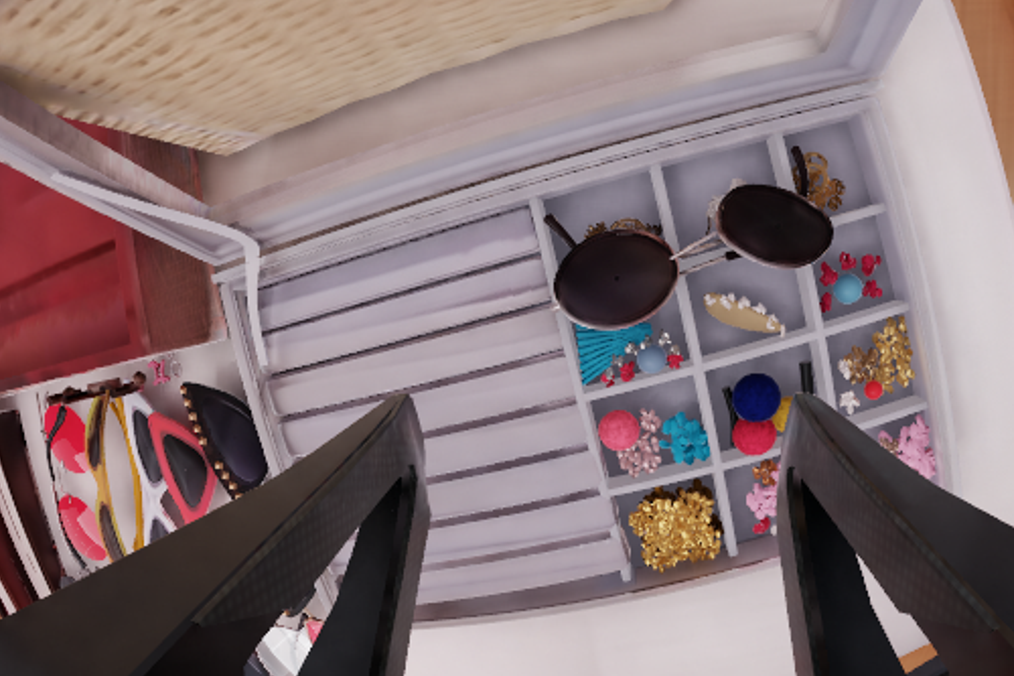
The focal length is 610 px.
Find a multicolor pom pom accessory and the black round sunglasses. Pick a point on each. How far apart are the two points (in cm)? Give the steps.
Multicolor pom pom accessory: pixel (745, 402), depth ≈ 25.2 cm
Black round sunglasses: pixel (647, 266), depth ≈ 24.0 cm
Difference across the image ≈ 7.3 cm
Depth difference = 25.2 − 24.0 = 1.2 cm
Straight-line distance = √(difference across the image² + depth difference²) = √(7.3² + 1.2²) = 7.4 cm
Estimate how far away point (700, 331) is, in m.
0.271
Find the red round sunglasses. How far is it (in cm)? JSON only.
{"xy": [67, 451], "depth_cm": 29.1}
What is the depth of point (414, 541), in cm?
8.8
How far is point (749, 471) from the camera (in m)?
0.271
